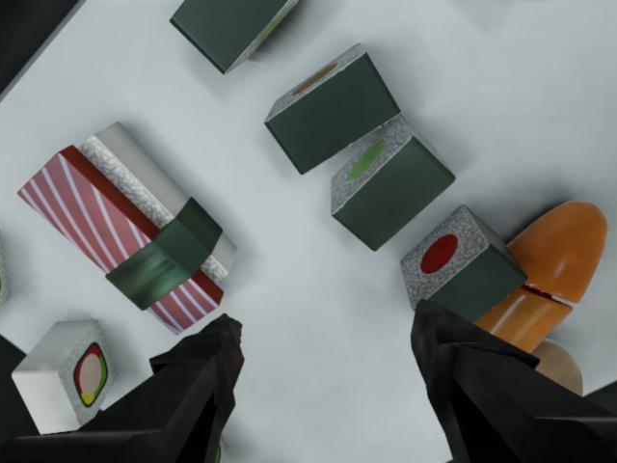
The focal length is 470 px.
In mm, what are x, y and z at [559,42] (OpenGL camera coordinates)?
(87, 65, -161)

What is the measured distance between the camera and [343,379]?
23.4 centimetres

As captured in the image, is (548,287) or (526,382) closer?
(526,382)

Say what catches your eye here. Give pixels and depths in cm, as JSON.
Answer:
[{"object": "sushi slice", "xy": [357, 191], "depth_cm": 15.0}]

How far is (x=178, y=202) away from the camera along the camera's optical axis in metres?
0.183

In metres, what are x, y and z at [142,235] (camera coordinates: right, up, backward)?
(-0.060, -0.002, -0.166)

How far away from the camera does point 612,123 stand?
0.173 meters

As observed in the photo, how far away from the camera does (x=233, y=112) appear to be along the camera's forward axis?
0.581 feet

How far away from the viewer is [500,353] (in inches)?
3.94

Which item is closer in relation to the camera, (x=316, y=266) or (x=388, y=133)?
(x=388, y=133)

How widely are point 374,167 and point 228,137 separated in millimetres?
63

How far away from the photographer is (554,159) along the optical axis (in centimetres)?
18.0

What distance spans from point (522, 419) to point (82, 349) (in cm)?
19.1

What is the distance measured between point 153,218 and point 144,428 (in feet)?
0.359

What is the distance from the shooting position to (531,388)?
8.6 cm

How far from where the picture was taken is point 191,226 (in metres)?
0.179

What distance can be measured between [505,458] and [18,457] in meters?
0.091

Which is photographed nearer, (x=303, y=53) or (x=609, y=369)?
(x=303, y=53)
